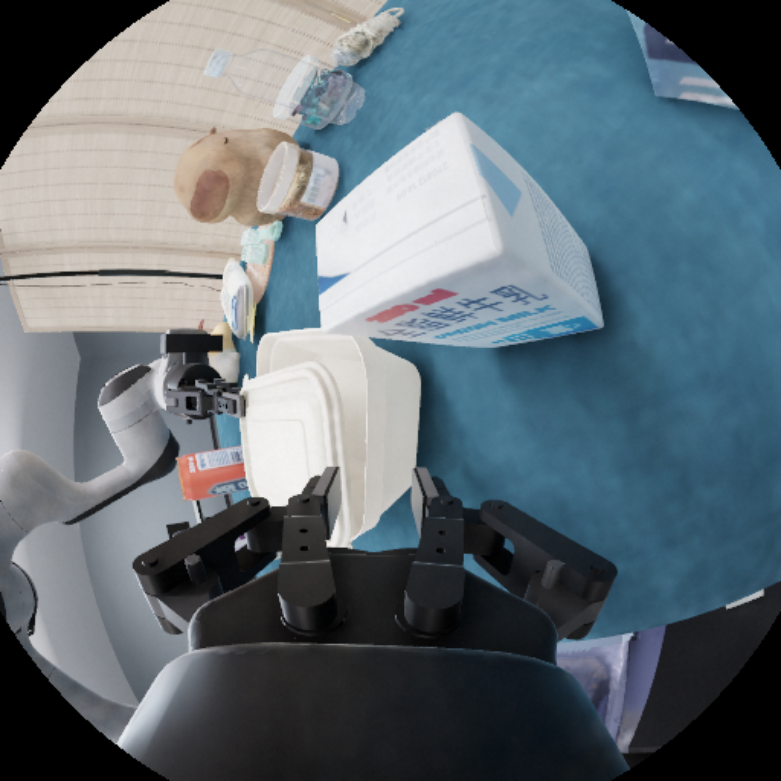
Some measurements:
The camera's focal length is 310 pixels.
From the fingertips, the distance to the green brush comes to 0.410 meters.
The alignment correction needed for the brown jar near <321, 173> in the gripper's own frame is 0.060 meters to the left and 0.257 meters up.
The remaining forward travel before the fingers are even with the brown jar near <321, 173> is 0.137 meters.
